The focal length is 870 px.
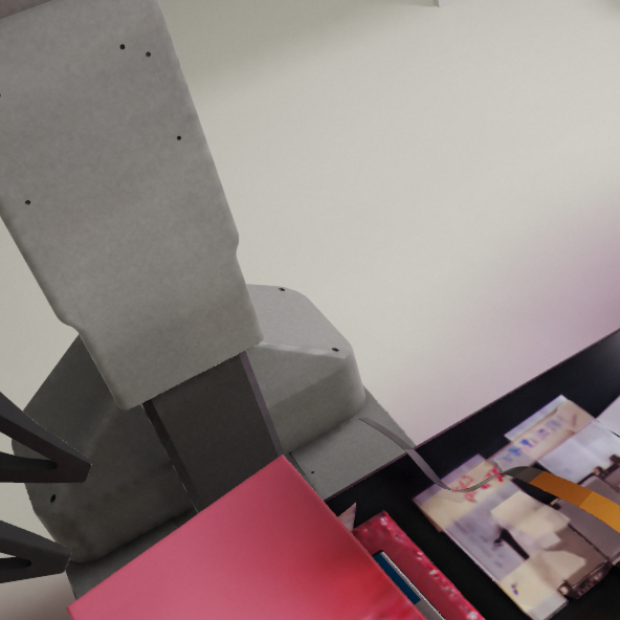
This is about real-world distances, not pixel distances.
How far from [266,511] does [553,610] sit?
183 millimetres

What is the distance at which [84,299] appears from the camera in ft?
2.628

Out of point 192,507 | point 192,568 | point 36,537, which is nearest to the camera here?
point 36,537

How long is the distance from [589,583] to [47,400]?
940mm

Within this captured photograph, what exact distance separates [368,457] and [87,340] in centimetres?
52.5

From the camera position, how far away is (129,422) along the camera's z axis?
114.2 cm

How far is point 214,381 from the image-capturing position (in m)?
0.940

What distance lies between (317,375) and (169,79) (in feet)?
1.887

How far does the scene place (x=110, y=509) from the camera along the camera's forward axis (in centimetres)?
116.6

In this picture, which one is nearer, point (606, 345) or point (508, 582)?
point (508, 582)

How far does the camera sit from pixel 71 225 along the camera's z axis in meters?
0.761

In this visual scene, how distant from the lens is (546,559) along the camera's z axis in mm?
478

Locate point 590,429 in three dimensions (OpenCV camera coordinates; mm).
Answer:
(181, 78, 546)

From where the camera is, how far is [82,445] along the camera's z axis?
44.90 inches

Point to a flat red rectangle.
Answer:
(425, 571)

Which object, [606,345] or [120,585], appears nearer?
[120,585]

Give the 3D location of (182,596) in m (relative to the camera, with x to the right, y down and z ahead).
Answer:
(-0.074, 0.168, 0.507)

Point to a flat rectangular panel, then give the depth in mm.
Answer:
(515,544), 493 mm

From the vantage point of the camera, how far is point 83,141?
72.9cm
